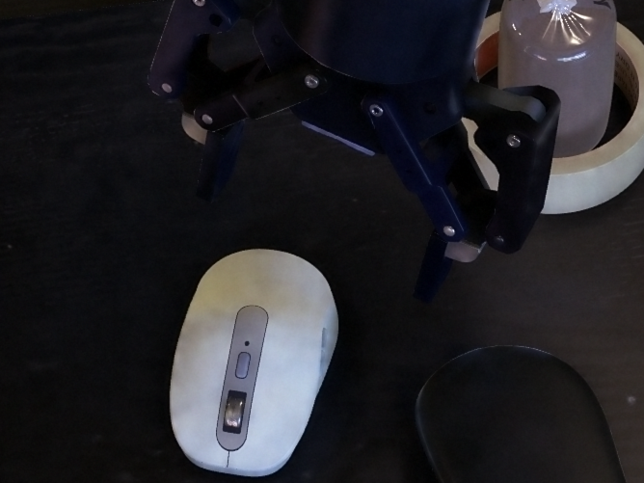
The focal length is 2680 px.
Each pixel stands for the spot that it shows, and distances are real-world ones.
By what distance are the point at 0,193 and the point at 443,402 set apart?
0.234m

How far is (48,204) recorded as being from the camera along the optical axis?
116.5 centimetres

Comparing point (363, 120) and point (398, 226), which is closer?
point (363, 120)

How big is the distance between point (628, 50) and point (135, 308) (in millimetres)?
241

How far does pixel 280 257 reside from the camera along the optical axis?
3.664ft

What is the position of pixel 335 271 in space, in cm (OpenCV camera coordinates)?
(0.6, 1.3, 114.2)

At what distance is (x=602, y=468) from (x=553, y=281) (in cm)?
12.3

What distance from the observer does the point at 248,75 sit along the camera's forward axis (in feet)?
3.232

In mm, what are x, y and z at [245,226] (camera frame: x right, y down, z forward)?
(-33, -7, 1156)

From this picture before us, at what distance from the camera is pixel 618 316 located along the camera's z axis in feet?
3.690

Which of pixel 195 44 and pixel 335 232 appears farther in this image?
pixel 335 232

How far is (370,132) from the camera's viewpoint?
96.4cm

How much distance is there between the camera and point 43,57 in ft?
3.968

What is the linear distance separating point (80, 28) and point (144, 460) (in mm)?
226

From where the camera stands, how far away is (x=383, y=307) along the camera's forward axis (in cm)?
113.1

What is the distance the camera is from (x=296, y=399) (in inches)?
42.53

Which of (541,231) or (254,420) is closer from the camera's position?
(254,420)
